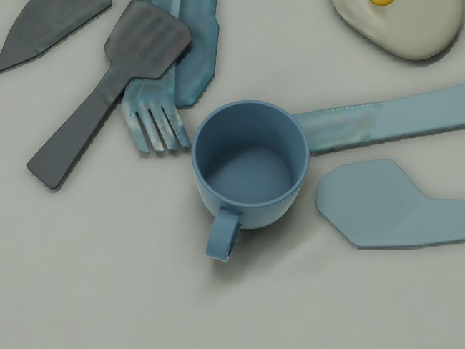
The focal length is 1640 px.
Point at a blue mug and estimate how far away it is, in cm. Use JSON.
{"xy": [258, 173], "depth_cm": 82.5}
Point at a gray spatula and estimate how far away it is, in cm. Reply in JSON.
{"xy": [151, 37], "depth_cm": 84.7}
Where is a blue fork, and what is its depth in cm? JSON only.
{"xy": [157, 91], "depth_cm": 83.7}
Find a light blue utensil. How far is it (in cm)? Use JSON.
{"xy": [454, 101], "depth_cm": 84.5}
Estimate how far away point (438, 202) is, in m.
0.824
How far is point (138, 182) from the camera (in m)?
0.822
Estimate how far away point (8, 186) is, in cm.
81.8
